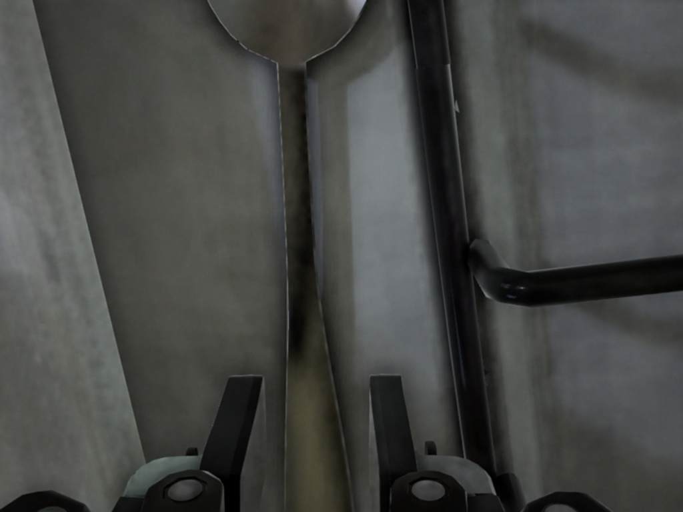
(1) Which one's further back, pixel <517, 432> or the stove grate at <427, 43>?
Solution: Pixel <517, 432>
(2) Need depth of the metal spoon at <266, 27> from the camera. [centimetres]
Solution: Around 15.5 cm
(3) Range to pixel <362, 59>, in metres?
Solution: Around 0.161 m
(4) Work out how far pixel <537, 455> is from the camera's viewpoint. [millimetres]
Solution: Around 204 mm
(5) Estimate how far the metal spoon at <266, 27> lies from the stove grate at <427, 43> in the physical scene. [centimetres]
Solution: Around 3.2 cm
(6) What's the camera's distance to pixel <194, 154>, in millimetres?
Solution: Around 171 mm
